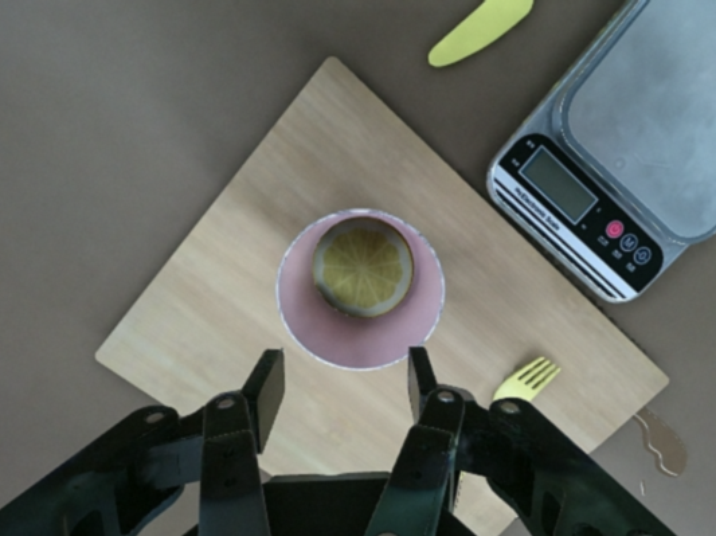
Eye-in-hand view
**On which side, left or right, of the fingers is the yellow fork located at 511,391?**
right

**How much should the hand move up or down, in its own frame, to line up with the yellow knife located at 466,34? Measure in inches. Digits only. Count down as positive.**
-6.7

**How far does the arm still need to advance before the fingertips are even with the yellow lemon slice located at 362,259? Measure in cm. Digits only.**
5.4

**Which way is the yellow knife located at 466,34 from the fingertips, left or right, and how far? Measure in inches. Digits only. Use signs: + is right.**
2.8

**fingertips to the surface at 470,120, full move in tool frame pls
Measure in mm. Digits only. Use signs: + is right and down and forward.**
78, -120, 110

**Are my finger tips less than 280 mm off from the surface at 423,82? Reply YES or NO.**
YES

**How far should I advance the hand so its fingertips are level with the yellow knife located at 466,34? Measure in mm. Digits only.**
105

